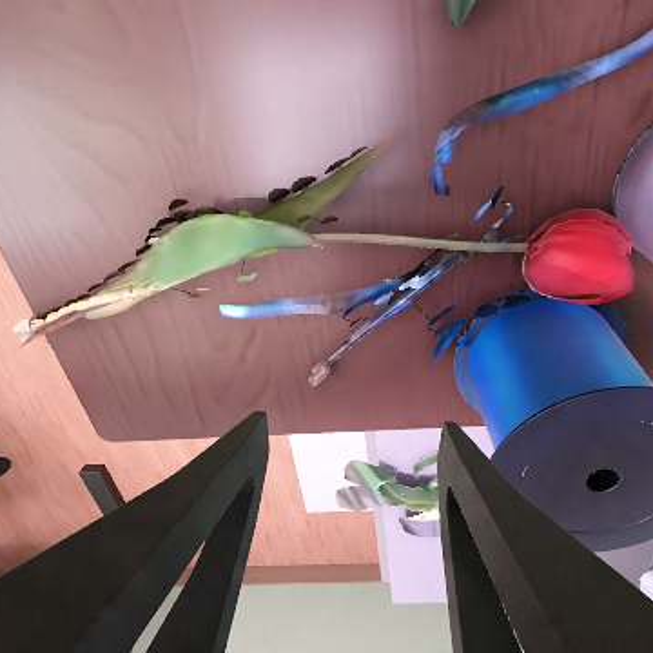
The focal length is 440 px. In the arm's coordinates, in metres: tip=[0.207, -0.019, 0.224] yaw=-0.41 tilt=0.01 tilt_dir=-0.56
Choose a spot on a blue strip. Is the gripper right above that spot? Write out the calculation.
Blue strip: pixel (298, 307)
Where the gripper would land: (367, 247)
Error right in the picture ≈ -0.037 m
Error up in the picture ≈ -0.036 m
Picture right, in the arm's axes = (cos(yaw), sin(yaw)) = (cos(-0.41), sin(-0.41)) = (0.917, -0.399)
Picture up, in the arm's axes = (-sin(yaw), cos(yaw)) = (0.399, 0.917)
Move = error right × picture right + error up × picture up = -0.037 × (0.917, -0.399) + (-0.036) × (0.399, 0.917) = (-0.048, -0.018) m
Target = tip + move = (0.207, -0.019) + (-0.048, -0.018) = (0.159, -0.037) m
Length of the move = √((-0.048)² + (-0.018)²) = 0.051 m
Lined up (within 0.02 m)? 0.051 ≥ 0.02, so no
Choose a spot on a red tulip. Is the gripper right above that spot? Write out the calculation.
Red tulip: pixel (565, 265)
Where the gripper would land: (367, 247)
Error right in the picture ≈ 0.085 m
Error up in the picture ≈ 0.008 m (measured in the arm's xy plane; from this camera angle, the point appears below the landing spot)
Picture right, in the arm's axes = (cos(yaw), sin(yaw)) = (cos(-0.41), sin(-0.41)) = (0.917, -0.399)
Picture up, in the arm's axes = (-sin(yaw), cos(yaw)) = (0.399, 0.917)
Move = error right × picture right + error up × picture up = 0.085 × (0.917, -0.399) + 0.008 × (0.399, 0.917) = (0.081, -0.027) m
Target = tip + move = (0.207, -0.019) + (0.081, -0.027) = (0.288, -0.046) m
Length of the move = √(0.081² + (-0.027)²) = 0.085 m
Lined up (within 0.02 m)? 0.085 ≥ 0.02, so no
